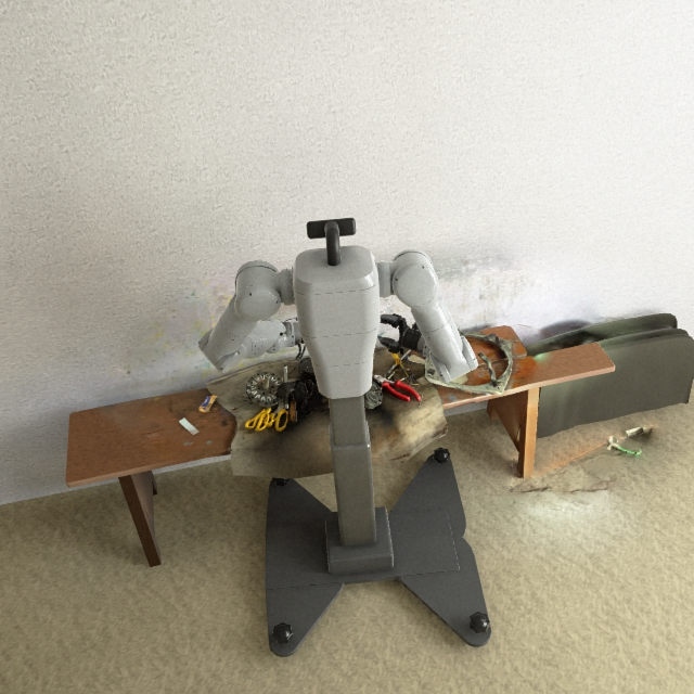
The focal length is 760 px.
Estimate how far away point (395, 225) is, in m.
2.554
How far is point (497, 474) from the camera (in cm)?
294.8
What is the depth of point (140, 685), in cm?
239.8
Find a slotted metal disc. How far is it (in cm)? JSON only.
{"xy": [270, 393], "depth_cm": 264.1}
